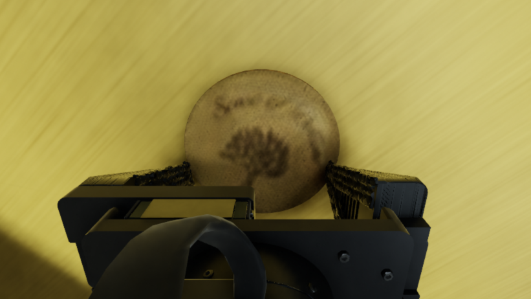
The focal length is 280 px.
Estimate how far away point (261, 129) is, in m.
0.177
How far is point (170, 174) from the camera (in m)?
0.148
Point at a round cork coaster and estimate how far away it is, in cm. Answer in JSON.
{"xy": [233, 145], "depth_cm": 18.1}
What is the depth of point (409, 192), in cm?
10.9
